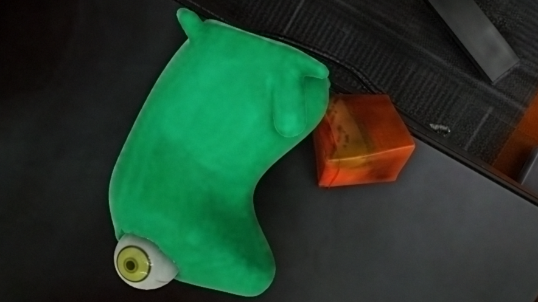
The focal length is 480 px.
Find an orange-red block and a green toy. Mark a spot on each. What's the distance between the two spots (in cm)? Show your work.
Orange-red block: at (358, 155), depth: about 20.6 cm
Green toy: at (215, 241), depth: about 19.6 cm
Offset in the image plane: about 6.8 cm
Depth offset = 20.6 - 19.6 = 1.0 cm
Straight-line distance = sqrt(offset in the image plane^2 + depth offset^2) = sqrt(6.8^2 + 1.0^2) = 6.9 cm
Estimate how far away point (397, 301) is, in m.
0.257
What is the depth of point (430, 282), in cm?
25.5
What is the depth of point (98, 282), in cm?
26.1
